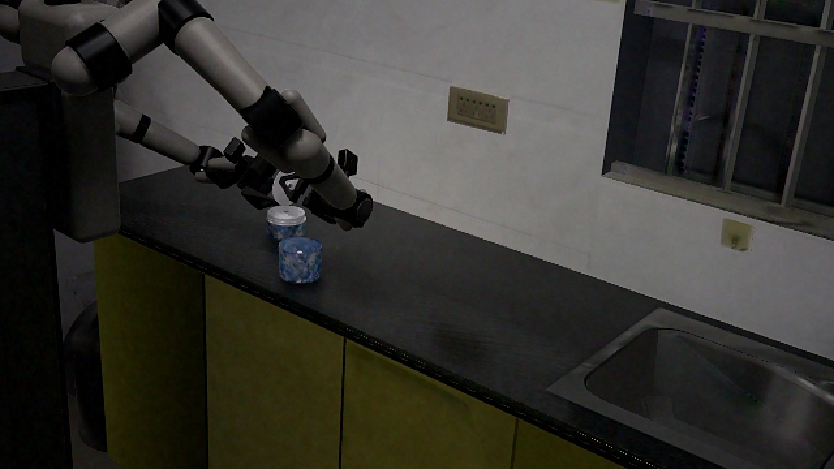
Input: How much is the width of the beige wall socket at pixel (x=490, y=112)?
Output: 0.08 m
Input: Tell me if the blue patterned cup at pixel (x=304, y=263) is wider than 0.2 m.
Output: nope
Input: Tell me how far it is between the beige wall socket at pixel (x=490, y=112) and the blue patterned cup at pixel (x=304, y=263).
Output: 0.54 m
